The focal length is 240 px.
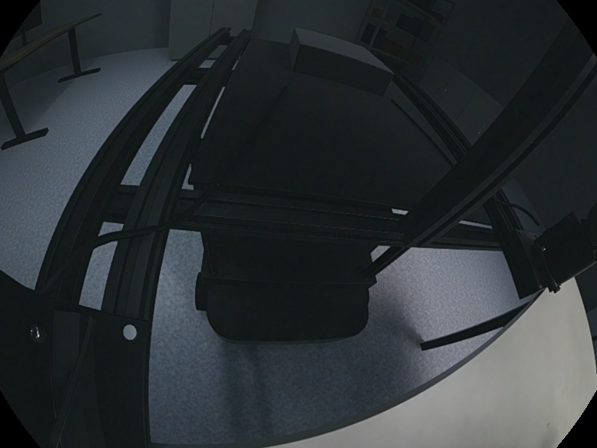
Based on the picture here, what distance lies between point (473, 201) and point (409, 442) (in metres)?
0.196

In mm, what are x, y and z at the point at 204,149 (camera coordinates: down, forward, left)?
(-83, 239, 105)

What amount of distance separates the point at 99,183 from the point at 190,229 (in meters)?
0.104

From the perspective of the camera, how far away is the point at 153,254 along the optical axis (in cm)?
14.6

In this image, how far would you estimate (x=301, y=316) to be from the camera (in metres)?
0.695

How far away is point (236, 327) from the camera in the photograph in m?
0.625

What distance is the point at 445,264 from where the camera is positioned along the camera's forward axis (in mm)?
1241

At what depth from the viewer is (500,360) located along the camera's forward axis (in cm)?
15.3

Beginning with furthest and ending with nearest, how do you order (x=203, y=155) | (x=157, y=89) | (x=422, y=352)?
(x=422, y=352)
(x=157, y=89)
(x=203, y=155)

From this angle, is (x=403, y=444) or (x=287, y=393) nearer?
(x=403, y=444)

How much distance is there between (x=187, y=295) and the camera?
80.5 centimetres

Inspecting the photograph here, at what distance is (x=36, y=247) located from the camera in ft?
2.090

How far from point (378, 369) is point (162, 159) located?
1023 mm

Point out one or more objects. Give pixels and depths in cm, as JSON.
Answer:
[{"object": "black cable", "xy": [94, 242], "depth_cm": 10.4}]

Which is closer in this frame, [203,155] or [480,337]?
[203,155]

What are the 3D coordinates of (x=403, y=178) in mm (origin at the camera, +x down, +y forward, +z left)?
(-64, 306, -148)

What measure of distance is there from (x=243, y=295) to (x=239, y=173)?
21.27 inches

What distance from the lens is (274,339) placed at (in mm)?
635
